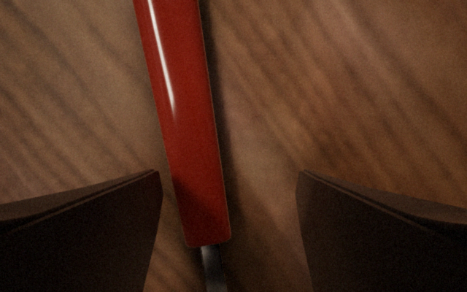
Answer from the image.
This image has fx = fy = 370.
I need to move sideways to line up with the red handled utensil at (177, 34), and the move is 0.015 m left.
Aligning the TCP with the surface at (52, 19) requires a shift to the left.
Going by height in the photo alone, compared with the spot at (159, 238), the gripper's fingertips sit higher.
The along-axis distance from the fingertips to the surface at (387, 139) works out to 0.022 m.
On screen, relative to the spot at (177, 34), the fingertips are lower.
